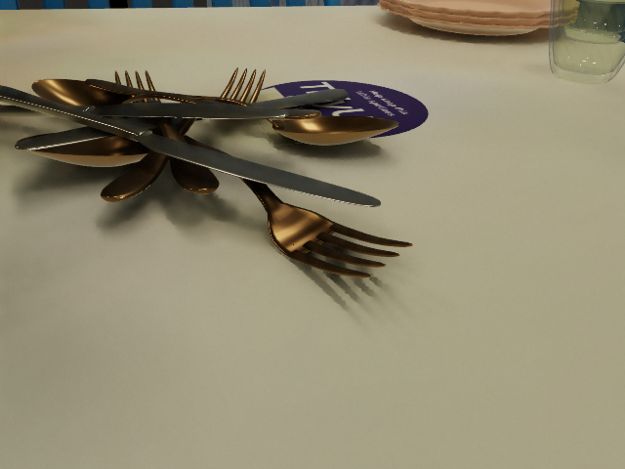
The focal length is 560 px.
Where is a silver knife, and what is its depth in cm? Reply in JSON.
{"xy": [139, 136], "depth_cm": 25.3}
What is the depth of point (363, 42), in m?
0.560
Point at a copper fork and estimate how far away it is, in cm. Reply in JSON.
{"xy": [286, 221], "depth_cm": 23.0}
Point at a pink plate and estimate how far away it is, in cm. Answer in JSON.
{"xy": [462, 27], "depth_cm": 59.6}
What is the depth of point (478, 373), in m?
0.167
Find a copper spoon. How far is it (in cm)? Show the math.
Pixel: (342, 131)
Endpoints: (277, 130), (386, 130)
Apparent size = 386 - 277 = 109 px
True size ≈ 5.9 cm
Distance from the camera = focal length · true size / apparent size = 560 · 5.9 / 109 = 30.3 cm
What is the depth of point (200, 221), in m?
0.240
